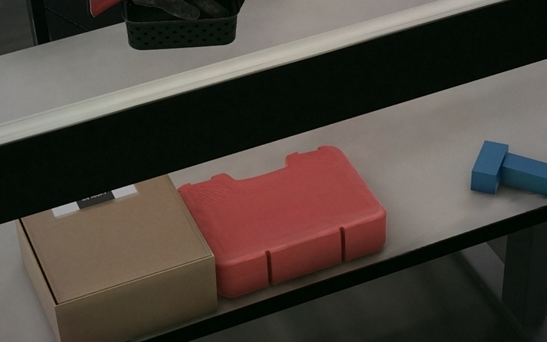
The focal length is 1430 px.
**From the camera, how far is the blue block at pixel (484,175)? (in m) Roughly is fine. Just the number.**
2.3

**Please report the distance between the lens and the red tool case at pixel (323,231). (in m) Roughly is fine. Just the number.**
2.1

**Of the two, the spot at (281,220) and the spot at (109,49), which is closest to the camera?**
spot at (281,220)

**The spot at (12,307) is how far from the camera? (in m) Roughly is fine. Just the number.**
2.1

